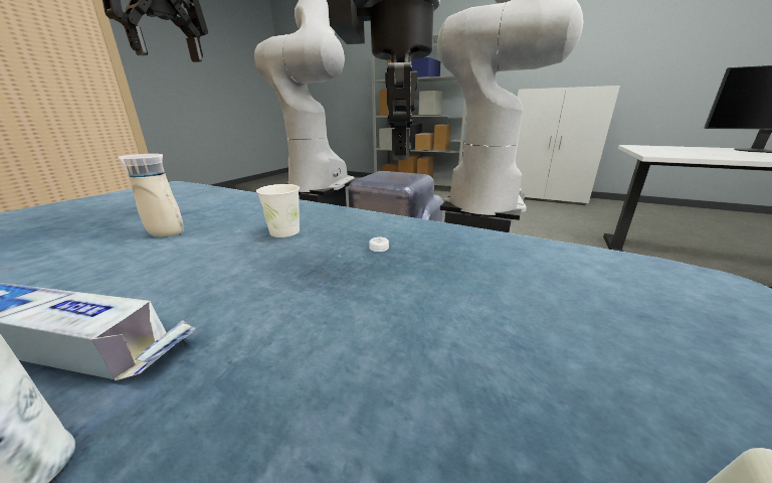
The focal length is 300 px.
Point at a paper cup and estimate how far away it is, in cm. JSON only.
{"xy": [278, 216], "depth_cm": 52.5}
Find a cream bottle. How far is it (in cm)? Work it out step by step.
Position in the image: (168, 222)
Edges: (149, 177), (166, 236)
Span in the image = √((166 - 149)² + (236 - 177)²) = 61 px
Physical span ≈ 10.7 cm
Depth = focal length × physical span / span in the image = 300 × 10.7 / 61 = 52.6 cm
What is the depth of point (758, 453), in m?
0.13
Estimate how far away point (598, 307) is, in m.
0.34
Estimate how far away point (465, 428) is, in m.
0.21
